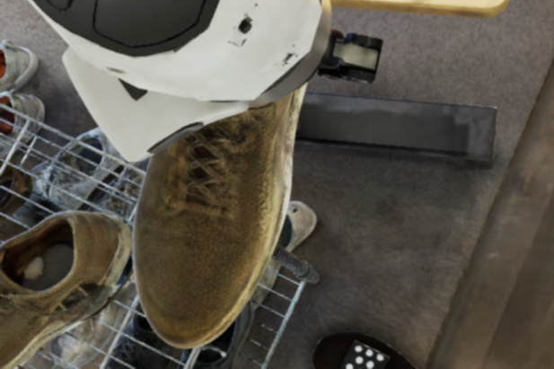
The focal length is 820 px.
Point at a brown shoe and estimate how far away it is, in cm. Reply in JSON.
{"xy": [45, 269], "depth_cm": 97.0}
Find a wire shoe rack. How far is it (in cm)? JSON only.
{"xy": [30, 118], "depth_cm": 105.6}
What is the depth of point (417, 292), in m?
1.521
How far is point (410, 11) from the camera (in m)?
0.746
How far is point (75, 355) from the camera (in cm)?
137.2
